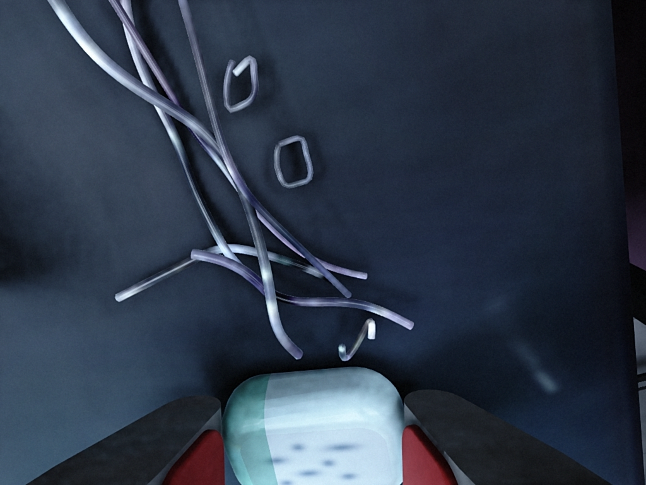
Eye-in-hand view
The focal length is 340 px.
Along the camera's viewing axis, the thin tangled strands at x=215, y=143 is 0.070 meters out.
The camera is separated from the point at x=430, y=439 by 0.086 meters.
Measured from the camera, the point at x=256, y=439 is 0.101 meters away.
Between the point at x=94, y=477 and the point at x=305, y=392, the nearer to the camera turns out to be the point at x=94, y=477.
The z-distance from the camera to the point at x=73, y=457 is 0.081 meters.
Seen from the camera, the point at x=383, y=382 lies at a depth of 0.109 meters.
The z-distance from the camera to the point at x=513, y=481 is 0.069 meters.
